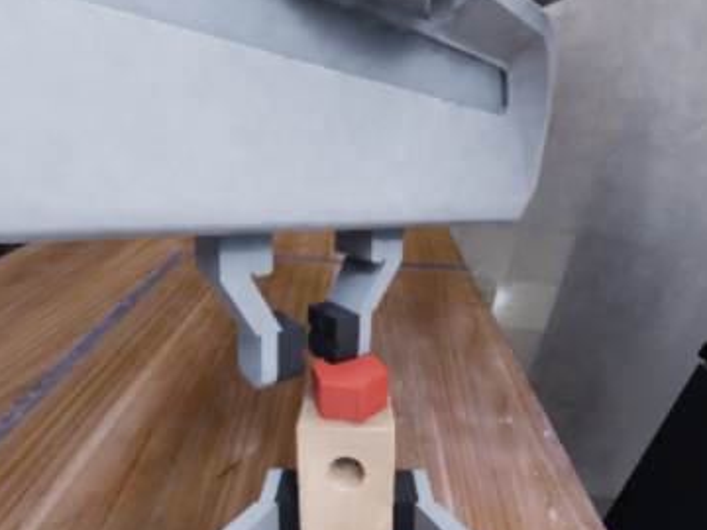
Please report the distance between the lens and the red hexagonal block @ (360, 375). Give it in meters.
0.115
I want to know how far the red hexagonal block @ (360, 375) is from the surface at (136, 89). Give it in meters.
0.091
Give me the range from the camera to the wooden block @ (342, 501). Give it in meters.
0.115
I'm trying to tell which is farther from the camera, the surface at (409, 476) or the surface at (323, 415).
surface at (409, 476)
